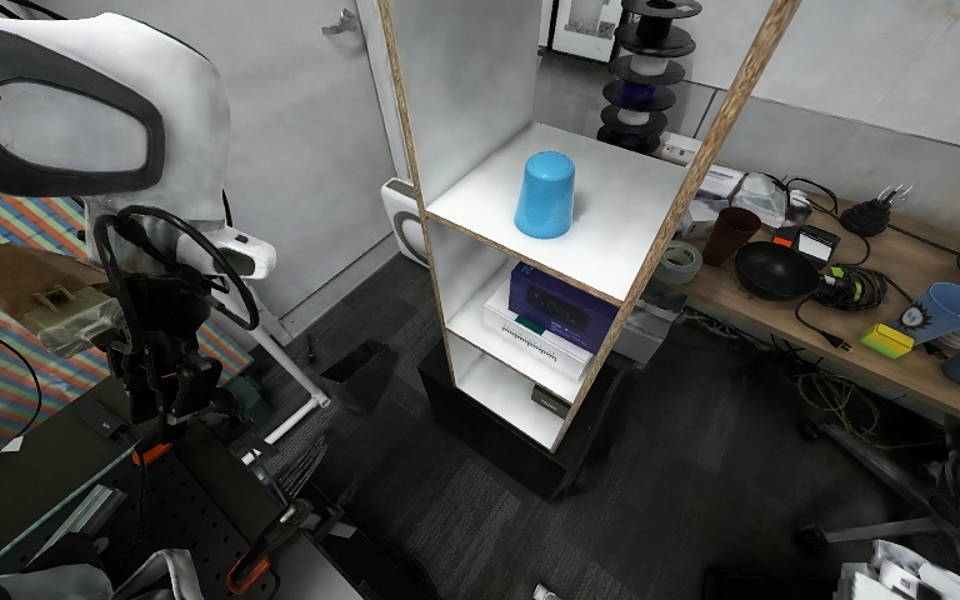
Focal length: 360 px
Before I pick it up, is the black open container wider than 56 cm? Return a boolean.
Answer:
false
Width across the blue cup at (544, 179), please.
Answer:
6.5 cm
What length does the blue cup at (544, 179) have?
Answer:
10.4 cm
